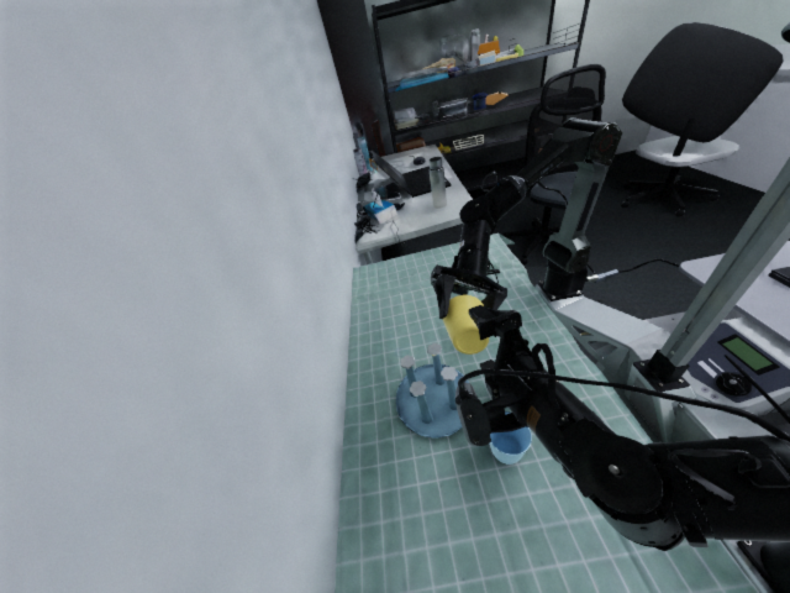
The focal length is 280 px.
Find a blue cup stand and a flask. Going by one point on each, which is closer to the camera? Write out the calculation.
Blue cup stand: at (437, 409), depth ≈ 63.6 cm
Flask: at (437, 169), depth ≈ 128.1 cm
Compare the depths: 63.6 < 128.1
Answer: blue cup stand
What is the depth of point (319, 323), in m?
0.640
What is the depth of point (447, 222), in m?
1.296
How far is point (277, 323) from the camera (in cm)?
45.4
